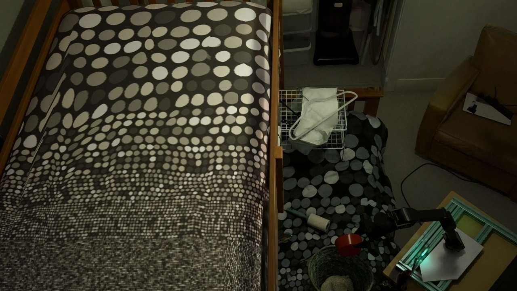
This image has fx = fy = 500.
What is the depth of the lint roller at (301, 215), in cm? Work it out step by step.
Real span ≈ 23.5 cm
Opposite edges: (286, 209), (328, 226)
Span in the image = √((328 − 286)² + (226 − 209)²) = 45 px
Depth = focal length × real span ÷ span in the image = 500 × 23.5 ÷ 45 = 261.1 cm
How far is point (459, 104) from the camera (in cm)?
343.1
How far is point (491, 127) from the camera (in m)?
3.303
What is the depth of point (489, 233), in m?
2.494
